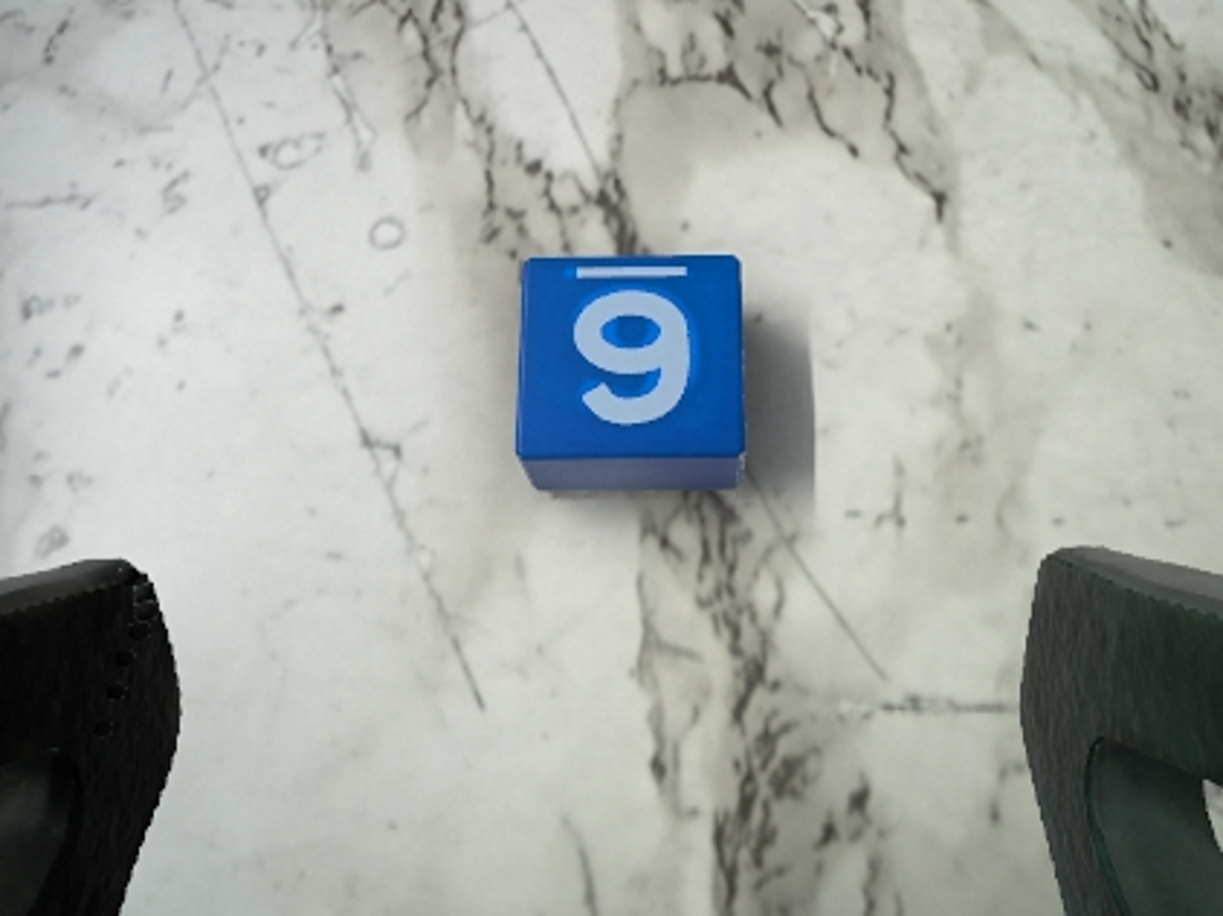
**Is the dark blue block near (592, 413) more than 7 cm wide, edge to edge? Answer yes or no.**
No.

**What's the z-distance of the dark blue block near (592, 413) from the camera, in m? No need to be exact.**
0.14

